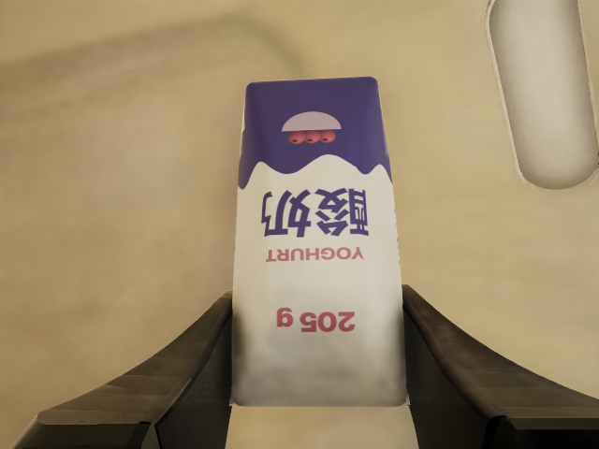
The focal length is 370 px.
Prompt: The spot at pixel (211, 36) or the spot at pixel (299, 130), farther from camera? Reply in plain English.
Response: the spot at pixel (211, 36)

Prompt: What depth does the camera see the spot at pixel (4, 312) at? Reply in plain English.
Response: 4.9 inches from the camera.

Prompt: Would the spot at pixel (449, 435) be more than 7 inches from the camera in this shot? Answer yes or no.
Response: no

